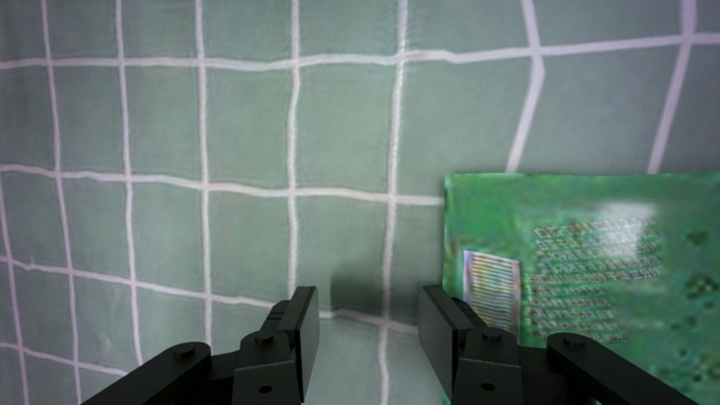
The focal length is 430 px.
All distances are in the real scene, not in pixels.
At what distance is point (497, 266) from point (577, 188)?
1.37 inches

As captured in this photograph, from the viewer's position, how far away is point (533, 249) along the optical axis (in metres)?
0.14

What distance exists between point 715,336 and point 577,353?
0.215ft

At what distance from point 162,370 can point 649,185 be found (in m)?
0.14

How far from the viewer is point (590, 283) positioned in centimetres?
13.3

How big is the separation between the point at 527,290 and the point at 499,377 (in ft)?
0.21

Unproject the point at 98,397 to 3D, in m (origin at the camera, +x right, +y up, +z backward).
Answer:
(-0.053, -0.040, -0.088)

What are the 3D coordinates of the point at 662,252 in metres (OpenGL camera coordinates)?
(0.091, -0.015, -0.129)

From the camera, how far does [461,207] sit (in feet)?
0.47

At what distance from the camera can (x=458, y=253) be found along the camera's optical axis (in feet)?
0.47

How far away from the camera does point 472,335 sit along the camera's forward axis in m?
0.11

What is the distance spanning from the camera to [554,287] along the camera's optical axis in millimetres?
136

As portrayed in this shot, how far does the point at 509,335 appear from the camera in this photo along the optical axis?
0.11 meters

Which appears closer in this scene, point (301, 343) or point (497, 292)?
point (301, 343)

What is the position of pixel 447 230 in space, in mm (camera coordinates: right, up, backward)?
(29, -9, -144)

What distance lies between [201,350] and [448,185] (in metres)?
0.09

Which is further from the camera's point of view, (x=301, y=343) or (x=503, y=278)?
(x=503, y=278)

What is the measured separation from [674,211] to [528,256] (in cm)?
4.3

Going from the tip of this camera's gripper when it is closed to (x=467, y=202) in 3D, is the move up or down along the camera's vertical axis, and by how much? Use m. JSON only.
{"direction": "up", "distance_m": 0.040}

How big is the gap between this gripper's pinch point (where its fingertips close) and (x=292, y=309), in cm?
3.2

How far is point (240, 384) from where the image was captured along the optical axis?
3.24 inches

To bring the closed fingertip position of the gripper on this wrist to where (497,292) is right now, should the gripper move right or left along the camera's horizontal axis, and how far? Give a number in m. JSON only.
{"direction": "right", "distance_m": 0.042}

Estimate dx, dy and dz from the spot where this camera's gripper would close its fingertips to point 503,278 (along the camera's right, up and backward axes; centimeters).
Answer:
(4.4, 1.5, 0.9)

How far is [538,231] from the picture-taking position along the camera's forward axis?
0.14 meters
